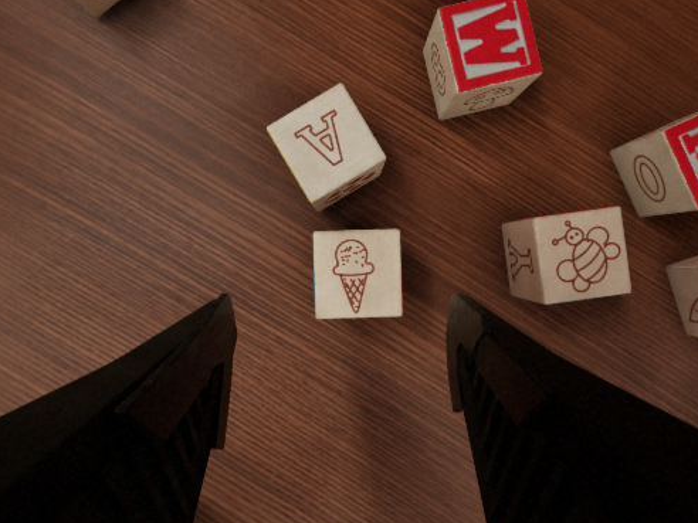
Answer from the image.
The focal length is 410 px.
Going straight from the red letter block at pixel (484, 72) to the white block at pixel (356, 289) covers 86 mm.
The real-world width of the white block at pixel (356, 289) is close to 30 mm.
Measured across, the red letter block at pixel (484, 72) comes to 40 mm.
